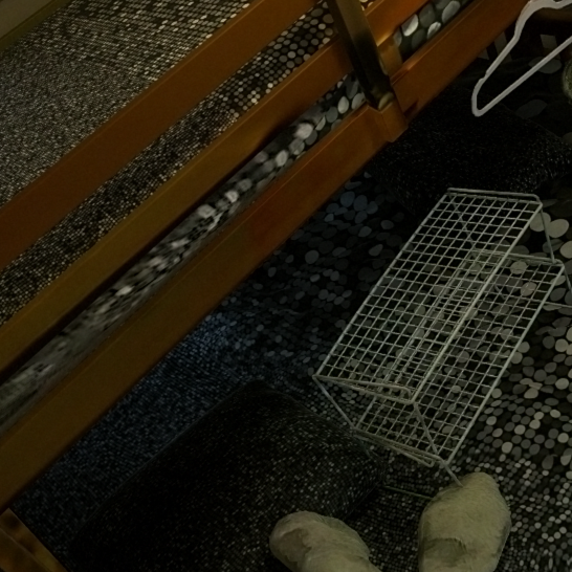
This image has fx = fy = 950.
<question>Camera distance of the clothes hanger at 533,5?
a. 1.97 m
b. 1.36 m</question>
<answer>a. 1.97 m</answer>
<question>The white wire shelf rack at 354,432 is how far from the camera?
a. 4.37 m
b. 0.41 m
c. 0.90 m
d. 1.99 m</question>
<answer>d. 1.99 m</answer>
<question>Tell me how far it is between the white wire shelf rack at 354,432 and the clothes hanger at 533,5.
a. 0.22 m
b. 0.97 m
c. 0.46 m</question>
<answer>b. 0.97 m</answer>
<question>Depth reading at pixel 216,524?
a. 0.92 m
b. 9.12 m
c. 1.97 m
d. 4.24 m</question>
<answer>c. 1.97 m</answer>
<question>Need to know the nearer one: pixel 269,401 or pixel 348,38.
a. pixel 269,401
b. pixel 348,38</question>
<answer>b. pixel 348,38</answer>
